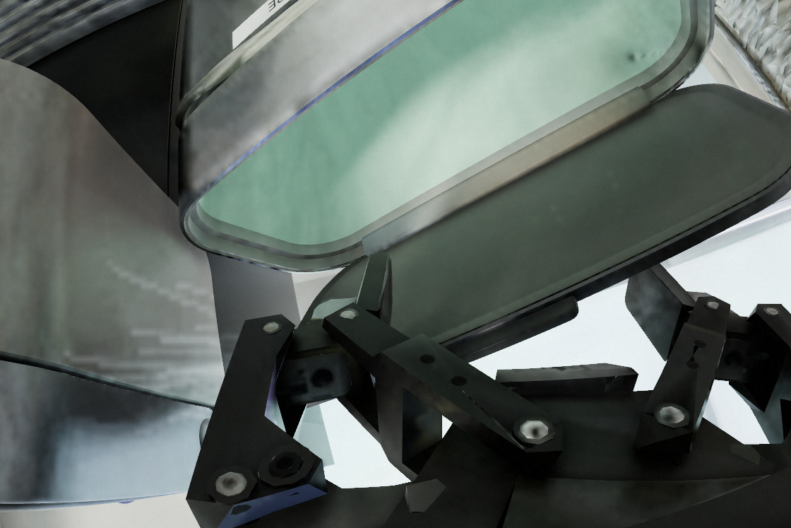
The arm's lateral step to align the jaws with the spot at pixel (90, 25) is 26 cm left.
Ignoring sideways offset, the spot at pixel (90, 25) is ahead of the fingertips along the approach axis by 12 cm.
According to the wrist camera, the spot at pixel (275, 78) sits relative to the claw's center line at 7 cm up.
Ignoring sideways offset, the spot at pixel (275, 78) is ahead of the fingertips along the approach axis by 1 cm.
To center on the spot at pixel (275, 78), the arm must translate left.
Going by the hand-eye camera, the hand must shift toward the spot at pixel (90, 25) up.
